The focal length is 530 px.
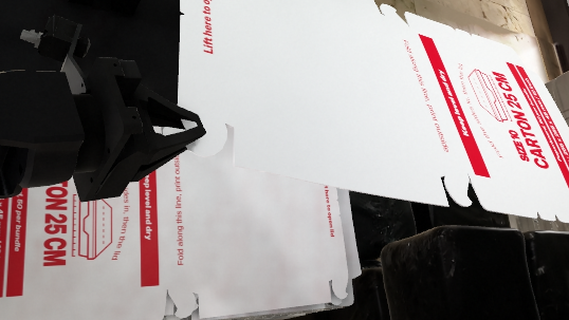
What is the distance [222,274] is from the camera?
0.913m

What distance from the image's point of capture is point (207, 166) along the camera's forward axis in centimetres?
96.0

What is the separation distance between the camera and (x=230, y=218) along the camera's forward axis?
0.949m

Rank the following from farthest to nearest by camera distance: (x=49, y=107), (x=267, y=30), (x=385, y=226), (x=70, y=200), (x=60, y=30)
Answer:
(x=385, y=226) → (x=70, y=200) → (x=267, y=30) → (x=60, y=30) → (x=49, y=107)

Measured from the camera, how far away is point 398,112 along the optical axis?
24.42 inches

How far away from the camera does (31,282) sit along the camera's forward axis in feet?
2.487

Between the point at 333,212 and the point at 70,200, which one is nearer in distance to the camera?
the point at 70,200

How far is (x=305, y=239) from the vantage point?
39.71 inches

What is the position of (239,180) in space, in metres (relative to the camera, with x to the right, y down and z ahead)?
(-0.082, 0.037, 0.982)

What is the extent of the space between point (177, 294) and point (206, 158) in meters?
0.239

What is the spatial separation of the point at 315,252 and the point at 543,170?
1.505 feet

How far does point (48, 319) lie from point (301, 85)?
0.495 m

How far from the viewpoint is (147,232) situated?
2.850 feet

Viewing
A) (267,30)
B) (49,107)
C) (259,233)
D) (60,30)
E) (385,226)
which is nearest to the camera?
(49,107)

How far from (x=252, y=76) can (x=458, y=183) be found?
273 mm

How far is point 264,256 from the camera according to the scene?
96.0cm

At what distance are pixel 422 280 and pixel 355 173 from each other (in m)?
0.583

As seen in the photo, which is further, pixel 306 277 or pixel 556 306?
pixel 556 306

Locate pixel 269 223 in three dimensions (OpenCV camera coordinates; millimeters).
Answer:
(-27, 117, 983)

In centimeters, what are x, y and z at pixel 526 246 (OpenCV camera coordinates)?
(54.9, 19.8, 115.9)

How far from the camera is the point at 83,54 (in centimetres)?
43.4

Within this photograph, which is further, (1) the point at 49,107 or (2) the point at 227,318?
(2) the point at 227,318

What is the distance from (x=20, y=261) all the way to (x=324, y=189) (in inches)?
21.35
